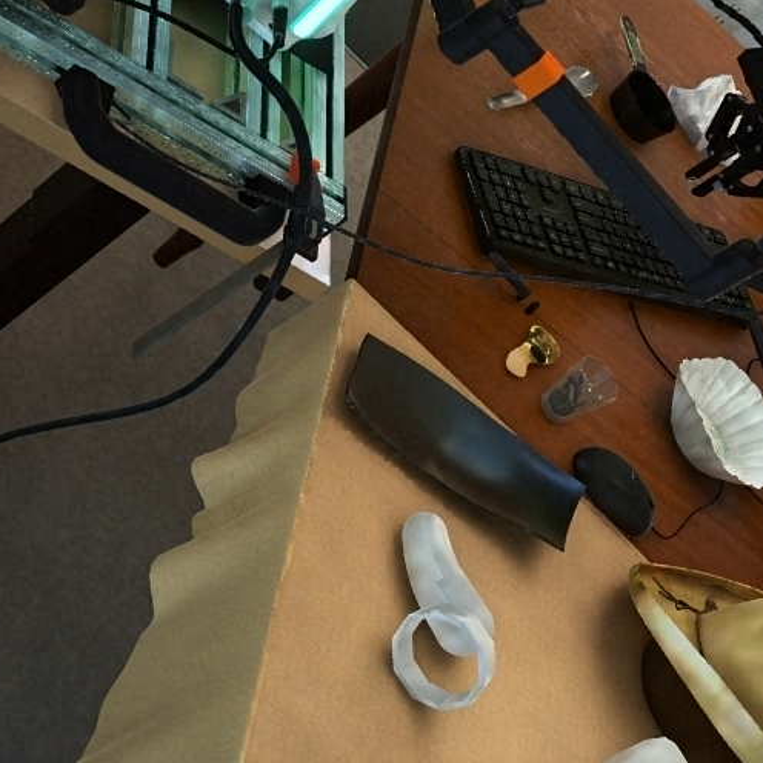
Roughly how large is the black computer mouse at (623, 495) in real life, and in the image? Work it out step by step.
True span ≈ 10.2 cm
Edges: (578, 450), (652, 524)
Apparent span = √((652 - 578)² + (524 - 450)²) = 105 px
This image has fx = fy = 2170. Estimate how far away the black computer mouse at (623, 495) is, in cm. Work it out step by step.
Depth = focal length × true span / apparent span = 2170 × 10.2 / 105 = 210.8 cm
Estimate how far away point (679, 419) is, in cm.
226.6
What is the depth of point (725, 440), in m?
2.340
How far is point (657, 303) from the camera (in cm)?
237.1
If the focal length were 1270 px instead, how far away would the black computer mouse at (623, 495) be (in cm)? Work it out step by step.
Depth = focal length × true span / apparent span = 1270 × 10.2 / 105 = 123.4 cm
